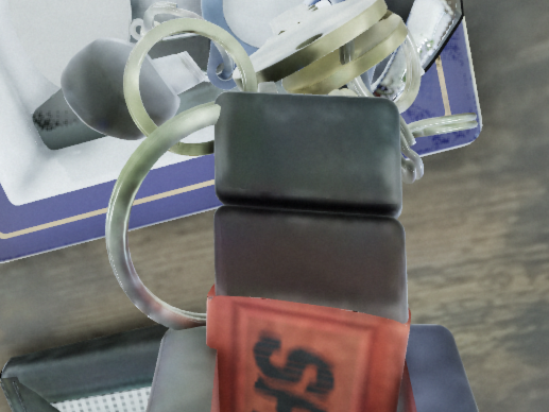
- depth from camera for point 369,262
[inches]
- Around 2.8in
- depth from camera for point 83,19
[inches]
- Around 8.6in
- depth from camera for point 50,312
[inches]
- Around 10.9in
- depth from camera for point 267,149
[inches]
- Around 2.8in
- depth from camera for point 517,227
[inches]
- Around 10.1in
